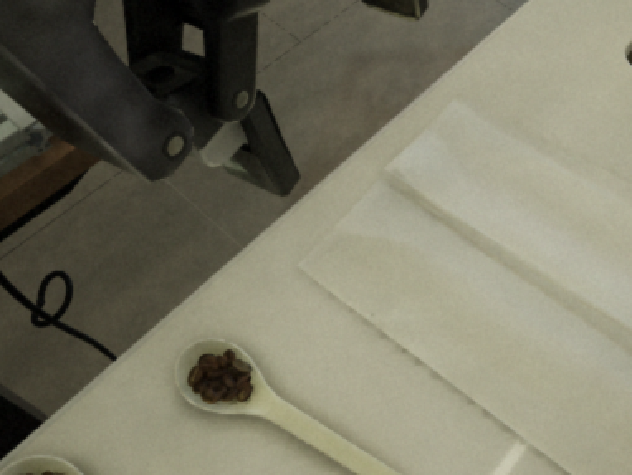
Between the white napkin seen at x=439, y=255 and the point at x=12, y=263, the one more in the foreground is the white napkin seen at x=439, y=255.
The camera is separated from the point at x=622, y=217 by 43.6 cm.
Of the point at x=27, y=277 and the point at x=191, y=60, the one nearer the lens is the point at x=191, y=60.
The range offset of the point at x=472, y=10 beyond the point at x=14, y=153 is 107.9 cm.
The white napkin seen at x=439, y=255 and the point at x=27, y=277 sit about 113.3 cm from each other.
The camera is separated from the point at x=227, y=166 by 19.0 cm.
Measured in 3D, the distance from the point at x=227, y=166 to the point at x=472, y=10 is 165.1 cm.
